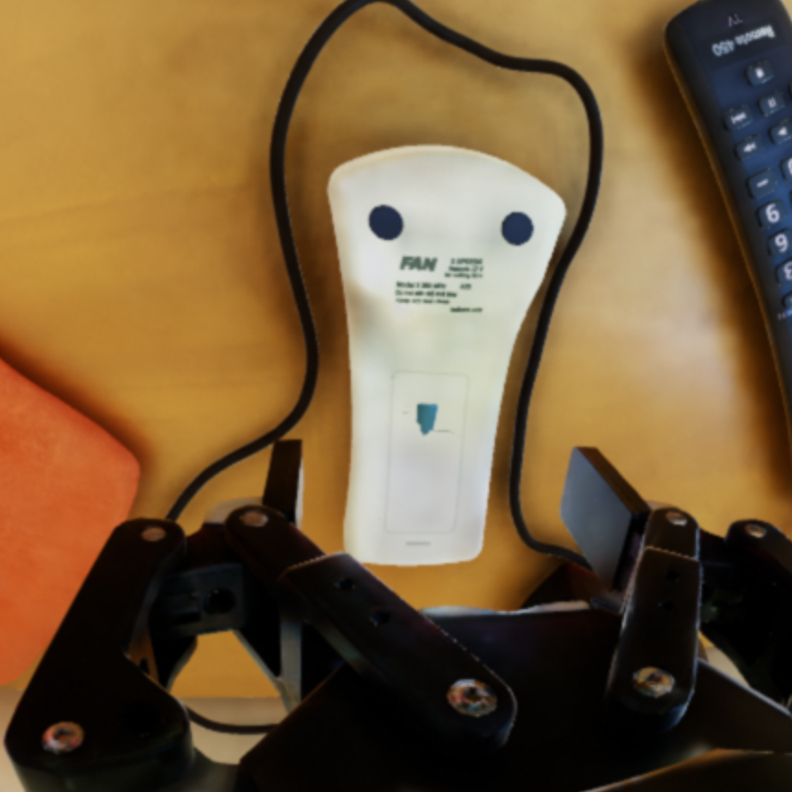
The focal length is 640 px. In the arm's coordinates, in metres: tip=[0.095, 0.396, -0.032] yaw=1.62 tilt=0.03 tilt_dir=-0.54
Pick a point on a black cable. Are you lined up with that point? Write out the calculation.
Black cable: at (322, 30)
Going straight down, the gripper lands at: (423, 434)
Error right in the image ≈ -0.034 m
Error up in the image ≈ 0.112 m
Image right, in the arm's axes = (cos(yaw), sin(yaw)) = (cos(1.62), sin(1.62)) = (-0.049, 0.999)
Image up, in the arm's axes = (-sin(yaw), cos(yaw)) = (-0.999, -0.049)
Move = error right * image right + error up * image up = -0.034 * (-0.049, 0.999) + 0.112 * (-0.999, -0.049) = (-0.110, -0.039) m
New position = tip + move = (0.095, 0.396) + (-0.110, -0.039) = (-0.015, 0.357) m
Distance to move = sqrt((-0.110)^2 + (-0.039)^2) = 0.117 m
Lined up (within 0.02 m)? 0.117 >= 0.02, so no
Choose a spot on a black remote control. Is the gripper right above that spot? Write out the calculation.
Black remote control: at (715, 39)
Going straight down, the gripper lands at: (423, 434)
Error right in the image ≈ 0.082 m
Error up in the image ≈ 0.131 m
Image right, in the arm's axes = (cos(yaw), sin(yaw)) = (cos(1.62), sin(1.62)) = (-0.049, 0.999)
Image up, in the arm's axes = (-sin(yaw), cos(yaw)) = (-0.999, -0.049)
Move = error right * image right + error up * image up = 0.082 * (-0.049, 0.999) + 0.131 * (-0.999, -0.049) = (-0.135, 0.075) m
New position = tip + move = (0.095, 0.396) + (-0.135, 0.075) = (-0.040, 0.471) m
Distance to move = sqrt((-0.135)^2 + 0.075^2) = 0.154 m
Lined up (within 0.02 m)? 0.154 >= 0.02, so no
